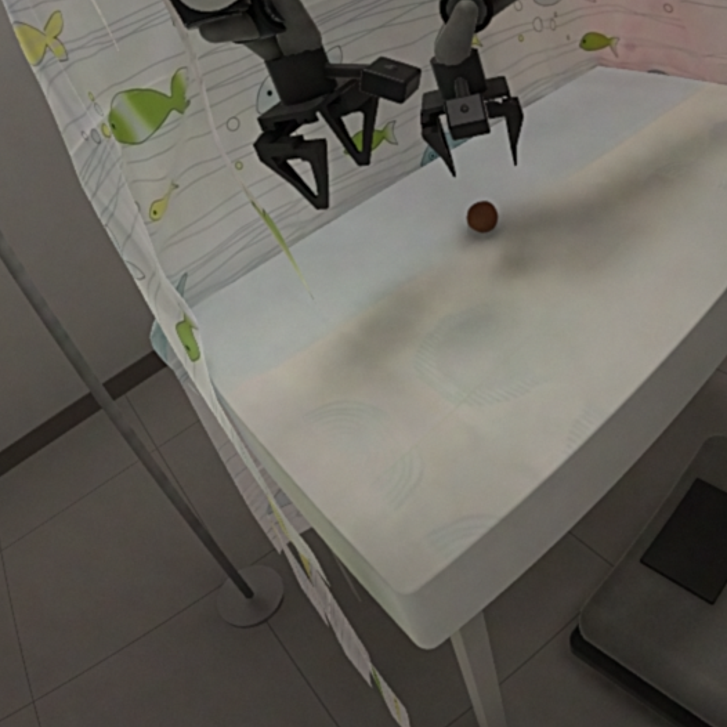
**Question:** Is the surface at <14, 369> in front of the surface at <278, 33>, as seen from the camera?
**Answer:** No.

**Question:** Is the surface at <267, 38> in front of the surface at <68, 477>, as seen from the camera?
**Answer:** Yes.

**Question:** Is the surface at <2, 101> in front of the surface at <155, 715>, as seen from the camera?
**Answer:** No.

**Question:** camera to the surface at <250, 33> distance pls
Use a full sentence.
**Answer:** From the lens, the surface at <250, 33> is about 46.7 cm away.

